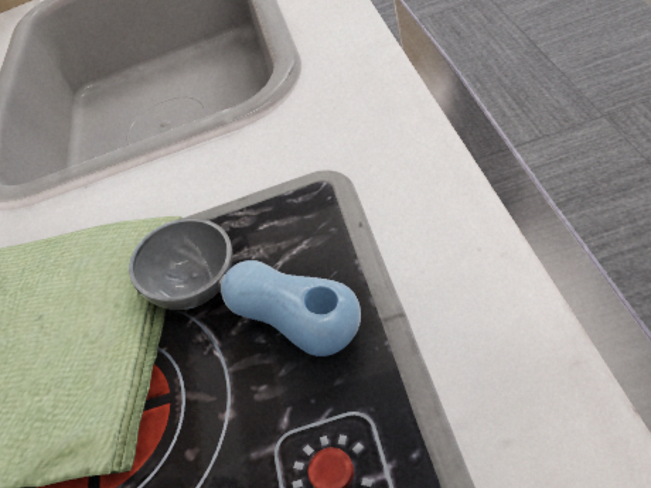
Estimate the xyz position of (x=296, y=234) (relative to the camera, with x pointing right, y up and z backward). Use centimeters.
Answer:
(-1.1, 0.4, -23.6)

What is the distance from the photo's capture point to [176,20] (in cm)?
47.8

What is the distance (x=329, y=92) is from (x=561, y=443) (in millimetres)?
183

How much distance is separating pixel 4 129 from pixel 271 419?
0.863ft

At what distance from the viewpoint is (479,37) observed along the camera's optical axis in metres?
1.399

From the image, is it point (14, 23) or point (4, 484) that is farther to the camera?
point (14, 23)

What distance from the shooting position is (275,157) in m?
0.275

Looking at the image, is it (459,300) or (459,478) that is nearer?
(459,478)

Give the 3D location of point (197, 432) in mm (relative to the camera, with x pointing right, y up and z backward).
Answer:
(-39, -57, -192)

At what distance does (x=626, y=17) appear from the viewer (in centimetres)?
131.9

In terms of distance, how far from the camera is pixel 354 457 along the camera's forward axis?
0.579 feet

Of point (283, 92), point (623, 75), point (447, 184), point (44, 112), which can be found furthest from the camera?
point (623, 75)

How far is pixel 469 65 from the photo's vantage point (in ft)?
4.407

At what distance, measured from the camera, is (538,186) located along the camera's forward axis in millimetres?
186

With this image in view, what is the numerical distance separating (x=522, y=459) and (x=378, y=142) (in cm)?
13.7

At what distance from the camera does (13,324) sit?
233mm

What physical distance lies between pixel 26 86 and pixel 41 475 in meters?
0.295

